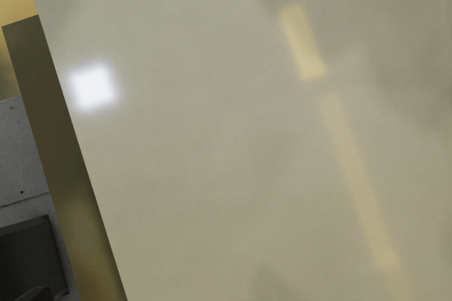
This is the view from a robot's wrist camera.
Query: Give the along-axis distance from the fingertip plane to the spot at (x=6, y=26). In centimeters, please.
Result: 26 cm forward.
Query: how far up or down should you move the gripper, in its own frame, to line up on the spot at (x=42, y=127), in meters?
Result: The up/down offset of the spot at (x=42, y=127) from the tool axis, in the gripper's own frame, is 0.07 m down.
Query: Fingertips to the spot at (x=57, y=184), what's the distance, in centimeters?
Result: Something like 27 cm.
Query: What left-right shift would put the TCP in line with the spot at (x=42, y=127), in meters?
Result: Close to 0.14 m to the left.
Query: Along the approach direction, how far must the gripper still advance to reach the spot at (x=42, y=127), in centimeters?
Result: Approx. 23 cm.
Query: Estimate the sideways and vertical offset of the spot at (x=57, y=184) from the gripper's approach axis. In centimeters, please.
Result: The gripper should go 13 cm to the left and 10 cm down.
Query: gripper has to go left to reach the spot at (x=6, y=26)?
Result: yep
